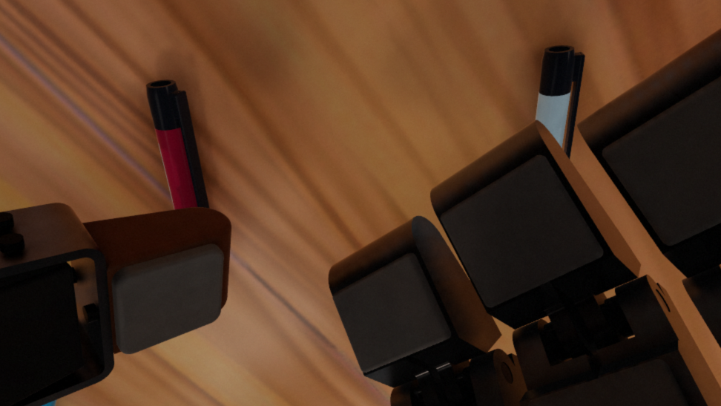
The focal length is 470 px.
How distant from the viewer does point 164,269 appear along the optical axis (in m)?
0.10

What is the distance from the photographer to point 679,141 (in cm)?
7.8

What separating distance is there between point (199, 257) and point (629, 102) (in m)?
0.09

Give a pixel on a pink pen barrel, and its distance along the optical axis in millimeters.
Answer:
[161,106], 142 millimeters

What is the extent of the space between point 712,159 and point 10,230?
125 mm

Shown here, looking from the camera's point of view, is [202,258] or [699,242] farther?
[202,258]

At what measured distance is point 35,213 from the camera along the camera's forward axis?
9.8 centimetres

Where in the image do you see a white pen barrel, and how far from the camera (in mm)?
(554, 88), 144 mm

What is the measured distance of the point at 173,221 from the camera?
11.4 cm

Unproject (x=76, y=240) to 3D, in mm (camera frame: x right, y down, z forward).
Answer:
(-55, 7, 93)

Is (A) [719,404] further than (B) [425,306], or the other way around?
(B) [425,306]

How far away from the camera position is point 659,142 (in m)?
0.08

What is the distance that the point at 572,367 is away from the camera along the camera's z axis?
0.10 metres

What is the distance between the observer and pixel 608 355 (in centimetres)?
9.2

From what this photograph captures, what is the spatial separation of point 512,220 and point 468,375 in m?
0.04

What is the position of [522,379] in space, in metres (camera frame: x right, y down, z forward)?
(0.039, 0.043, 0.115)

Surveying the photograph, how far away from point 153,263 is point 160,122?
0.06 m

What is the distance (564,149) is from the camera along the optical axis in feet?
0.52
